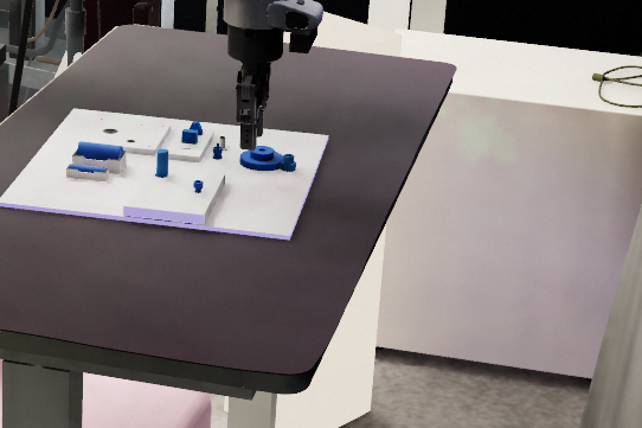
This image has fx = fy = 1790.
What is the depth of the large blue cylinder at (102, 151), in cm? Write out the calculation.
Actual size ≈ 6.1 cm
Edges: (77, 149), (121, 154)
Size in the image = √((121 − 77)² + (154 − 149)²) = 44 px
Distance = focal length × actual size / size in the image = 1790 × 6.1 / 44 = 248.2 cm
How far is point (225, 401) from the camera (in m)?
3.55
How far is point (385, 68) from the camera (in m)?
2.95
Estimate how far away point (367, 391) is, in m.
3.57
